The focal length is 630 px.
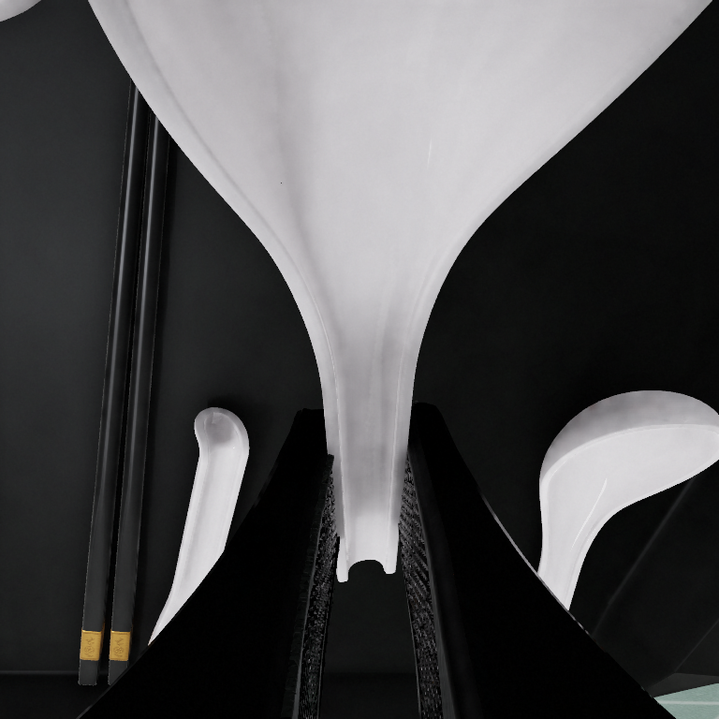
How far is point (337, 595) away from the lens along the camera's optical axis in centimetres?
21.8

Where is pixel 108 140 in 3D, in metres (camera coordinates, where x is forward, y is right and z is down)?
(0.123, -0.050, -0.043)

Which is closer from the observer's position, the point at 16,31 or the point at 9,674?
the point at 16,31

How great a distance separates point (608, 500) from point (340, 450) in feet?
0.40

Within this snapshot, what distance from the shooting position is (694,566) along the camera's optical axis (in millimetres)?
201

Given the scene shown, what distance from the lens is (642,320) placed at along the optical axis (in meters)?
0.16

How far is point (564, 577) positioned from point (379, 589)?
0.06 m

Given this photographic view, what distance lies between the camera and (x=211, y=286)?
0.14 metres

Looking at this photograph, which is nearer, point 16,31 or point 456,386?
point 16,31

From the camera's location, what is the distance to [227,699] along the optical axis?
6.1 centimetres

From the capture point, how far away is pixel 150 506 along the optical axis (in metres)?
0.18

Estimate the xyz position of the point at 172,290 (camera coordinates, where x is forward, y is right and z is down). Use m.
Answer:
(0.144, -0.043, -0.016)

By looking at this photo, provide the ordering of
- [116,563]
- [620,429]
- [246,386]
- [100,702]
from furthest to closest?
1. [116,563]
2. [246,386]
3. [620,429]
4. [100,702]

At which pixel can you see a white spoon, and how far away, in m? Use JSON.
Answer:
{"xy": [675, 439], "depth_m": 0.160}

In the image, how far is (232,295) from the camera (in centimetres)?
14.6

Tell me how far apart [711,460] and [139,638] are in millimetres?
195

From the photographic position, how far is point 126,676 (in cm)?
6.3

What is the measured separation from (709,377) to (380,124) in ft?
0.48
